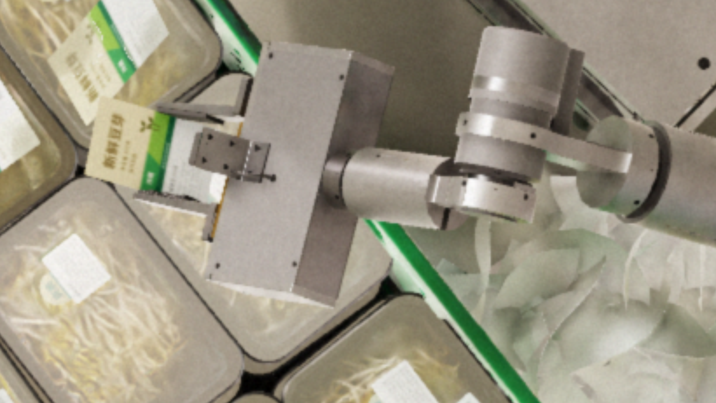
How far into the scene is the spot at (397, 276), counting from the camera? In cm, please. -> 459 cm.
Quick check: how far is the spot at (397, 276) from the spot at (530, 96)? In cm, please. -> 42 cm.
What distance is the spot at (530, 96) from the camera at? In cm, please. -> 420 cm.
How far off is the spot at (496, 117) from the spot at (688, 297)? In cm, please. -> 105 cm.
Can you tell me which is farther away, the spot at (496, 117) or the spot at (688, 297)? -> The spot at (688, 297).
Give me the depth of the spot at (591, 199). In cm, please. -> 426 cm.
